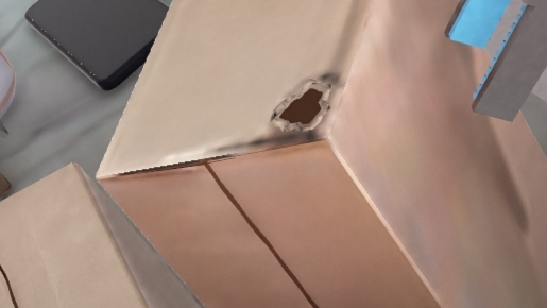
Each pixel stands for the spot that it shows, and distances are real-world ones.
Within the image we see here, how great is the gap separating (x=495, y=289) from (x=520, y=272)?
0.032 metres

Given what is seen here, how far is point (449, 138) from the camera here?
648 millimetres

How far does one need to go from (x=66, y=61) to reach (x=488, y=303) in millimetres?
548

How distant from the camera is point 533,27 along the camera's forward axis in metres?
0.536

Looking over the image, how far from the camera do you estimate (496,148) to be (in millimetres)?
689

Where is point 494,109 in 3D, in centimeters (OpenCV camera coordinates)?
(8.3, -1.7, 55.9)

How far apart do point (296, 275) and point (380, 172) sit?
0.224 feet

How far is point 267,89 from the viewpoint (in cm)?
59.8

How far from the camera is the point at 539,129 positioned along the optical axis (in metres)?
0.820

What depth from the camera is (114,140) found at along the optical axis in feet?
2.060

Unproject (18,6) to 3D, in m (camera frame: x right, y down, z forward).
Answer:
(-0.206, -0.119, 1.225)

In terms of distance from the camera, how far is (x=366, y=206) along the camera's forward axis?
1.913 ft

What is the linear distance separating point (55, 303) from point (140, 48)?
0.410m

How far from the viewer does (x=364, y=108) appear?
58.5cm
